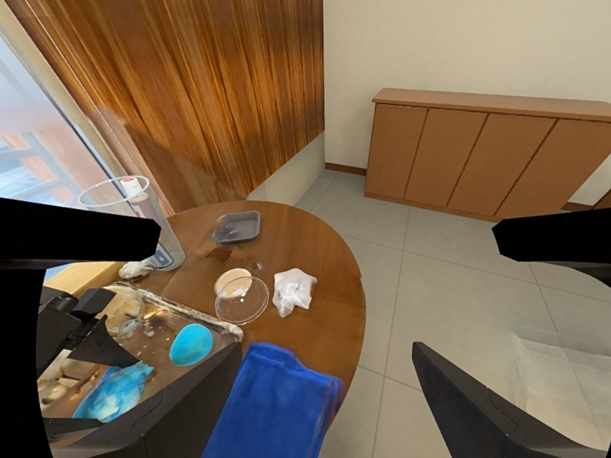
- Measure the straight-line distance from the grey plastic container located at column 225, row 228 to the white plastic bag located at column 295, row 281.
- Just about 10.1 inches.
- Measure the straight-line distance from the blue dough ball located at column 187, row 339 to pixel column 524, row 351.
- Just about 55.9 inches.
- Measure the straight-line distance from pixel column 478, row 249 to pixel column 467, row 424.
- Just about 69.7 inches.
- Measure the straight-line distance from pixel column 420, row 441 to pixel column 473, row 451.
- Just about 42.2 inches.
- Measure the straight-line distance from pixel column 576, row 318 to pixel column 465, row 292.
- Just about 21.5 inches.
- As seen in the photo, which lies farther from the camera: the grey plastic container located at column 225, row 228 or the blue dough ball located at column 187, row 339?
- Probably the grey plastic container.
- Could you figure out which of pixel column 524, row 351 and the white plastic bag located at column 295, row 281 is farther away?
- Pixel column 524, row 351 is further.
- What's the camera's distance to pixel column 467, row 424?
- 2.5 inches or so.
